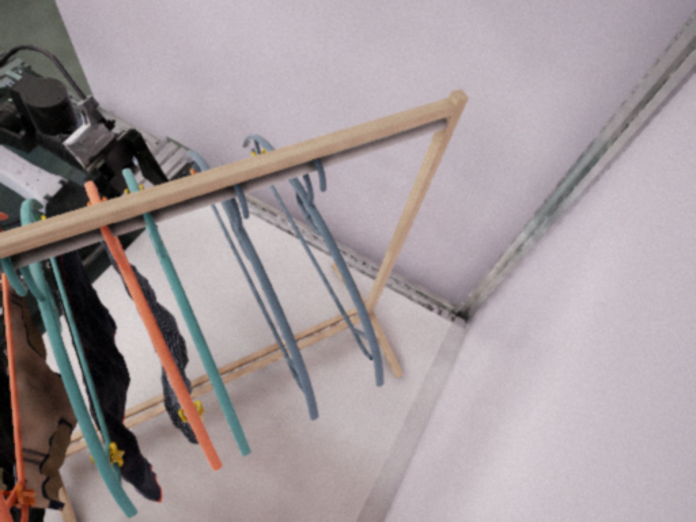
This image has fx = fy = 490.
Q1. Camera distance of the spot at (460, 313)? I need it in meters. No need to be exact. Answer in a sentence.
A1. In this image, the depth of the spot at (460, 313) is roughly 1.09 m.

Q2. Tell me how far into the scene the spot at (110, 480) sits, measured from the camera. I need it in meters. No need to be exact. Answer in a sentence.
A2. Judging by eye, the spot at (110, 480) is 0.43 m from the camera.

Q3. Which one's nearer, the teal hanger seen at (42, 291) or the wooden clothes rack seen at (26, 246)? Answer in a sentence.
A3. Comparing the teal hanger seen at (42, 291) and the wooden clothes rack seen at (26, 246), the smaller distance from the camera belongs to the wooden clothes rack.

Q4. Find the distance between the orange hanger seen at (10, 348) and the camera. I need it in meters. No need to be exact. Answer in a sentence.
A4. The orange hanger seen at (10, 348) appears at a camera distance of 0.51 m.

